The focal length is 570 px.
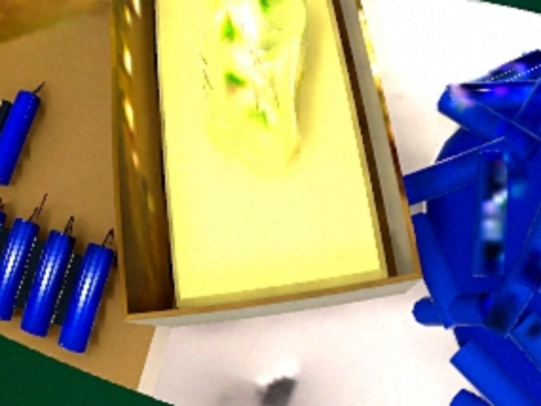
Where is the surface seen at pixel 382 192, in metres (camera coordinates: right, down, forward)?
(0.066, -0.006, 0.330)

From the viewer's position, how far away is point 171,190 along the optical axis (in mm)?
329

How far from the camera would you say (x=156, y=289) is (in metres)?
0.31

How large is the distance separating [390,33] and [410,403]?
0.23m

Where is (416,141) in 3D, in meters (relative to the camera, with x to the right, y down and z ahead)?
(0.090, -0.037, 0.342)

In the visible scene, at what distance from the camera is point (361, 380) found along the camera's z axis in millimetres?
312

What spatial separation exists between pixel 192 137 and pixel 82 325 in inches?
5.16

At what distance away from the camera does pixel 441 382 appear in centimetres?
30.6

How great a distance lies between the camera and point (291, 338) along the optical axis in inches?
12.74

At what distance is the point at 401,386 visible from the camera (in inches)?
12.14

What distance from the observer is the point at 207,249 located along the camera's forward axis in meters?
0.32

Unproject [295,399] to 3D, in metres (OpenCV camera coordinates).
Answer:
(0.014, 0.113, 0.315)

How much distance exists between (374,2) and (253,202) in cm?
16.5

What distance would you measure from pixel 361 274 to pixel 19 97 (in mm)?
257

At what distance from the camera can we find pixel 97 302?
0.33 meters

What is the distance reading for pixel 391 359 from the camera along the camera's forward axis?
31.3 cm

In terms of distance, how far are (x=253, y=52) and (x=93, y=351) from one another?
0.20m
